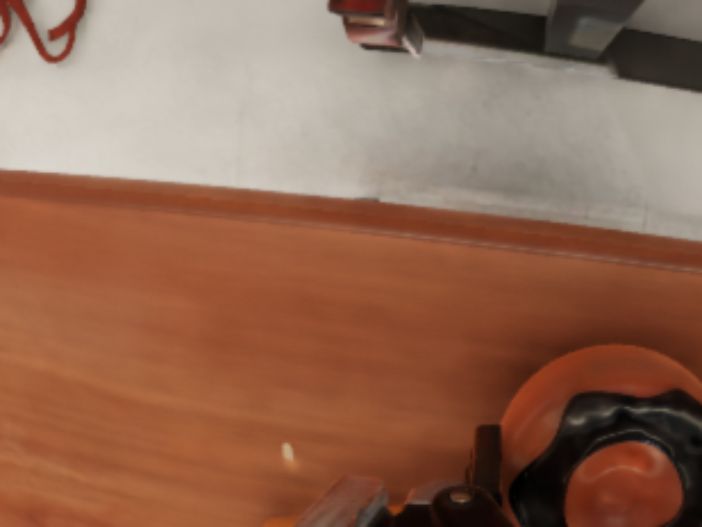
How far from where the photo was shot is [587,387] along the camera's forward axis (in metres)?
0.131

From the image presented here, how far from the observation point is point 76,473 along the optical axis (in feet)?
0.710

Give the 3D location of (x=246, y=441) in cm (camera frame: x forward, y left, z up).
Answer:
(19.5, 3.4, -5.5)

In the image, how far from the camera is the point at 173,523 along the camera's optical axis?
0.685 ft

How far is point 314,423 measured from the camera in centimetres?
18.8

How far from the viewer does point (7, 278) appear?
209 millimetres

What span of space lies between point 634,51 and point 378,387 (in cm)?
77.2

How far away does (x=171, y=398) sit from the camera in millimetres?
199

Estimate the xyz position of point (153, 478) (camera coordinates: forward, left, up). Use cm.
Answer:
(20.7, 7.0, -7.1)

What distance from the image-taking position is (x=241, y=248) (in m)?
0.185

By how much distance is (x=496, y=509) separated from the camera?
10.6 centimetres

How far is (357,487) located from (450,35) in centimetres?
81.7

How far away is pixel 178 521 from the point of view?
0.683 feet

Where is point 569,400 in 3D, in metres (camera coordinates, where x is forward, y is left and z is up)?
(0.132, -0.046, -0.030)

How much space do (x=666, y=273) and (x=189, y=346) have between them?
0.140m

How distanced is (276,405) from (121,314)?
58 millimetres
